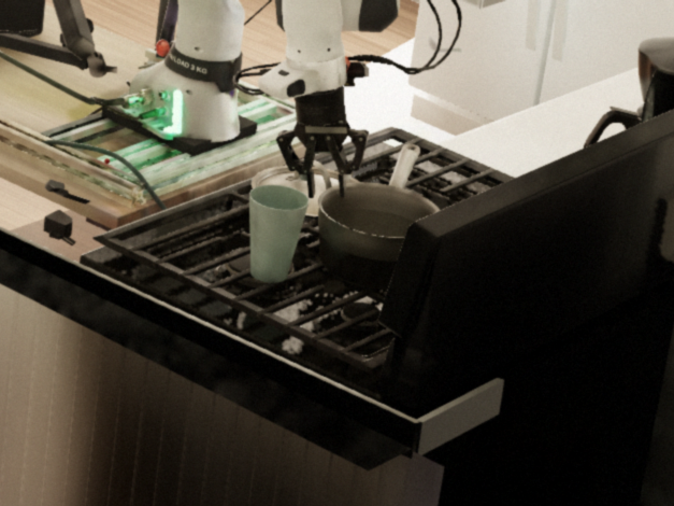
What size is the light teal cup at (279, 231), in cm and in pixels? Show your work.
Real size ≈ 14.5 cm
Opposite edges: (279, 185), (279, 281)
Size in pixels = 281 - 185 = 96 px
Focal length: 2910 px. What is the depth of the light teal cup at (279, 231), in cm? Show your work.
Depth = focal length * real size / size in pixels = 2910 * 14.5 / 96 = 439.5 cm
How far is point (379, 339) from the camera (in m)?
4.269
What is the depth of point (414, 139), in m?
4.946
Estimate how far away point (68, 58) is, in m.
4.381
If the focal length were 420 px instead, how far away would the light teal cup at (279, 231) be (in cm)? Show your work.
Depth = focal length * real size / size in pixels = 420 * 14.5 / 96 = 63.4 cm
